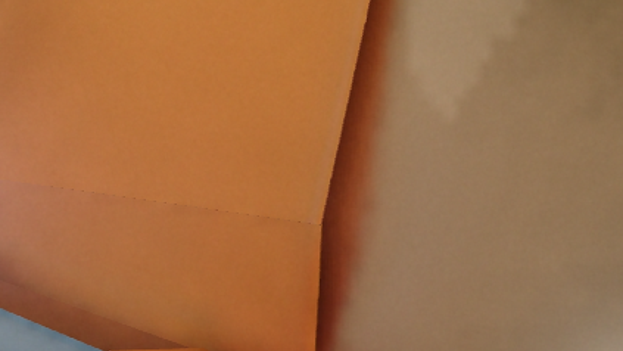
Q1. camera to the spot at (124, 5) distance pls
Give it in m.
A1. 0.283 m

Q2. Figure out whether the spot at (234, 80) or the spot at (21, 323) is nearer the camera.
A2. The spot at (234, 80)

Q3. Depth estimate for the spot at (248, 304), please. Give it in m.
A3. 0.197 m

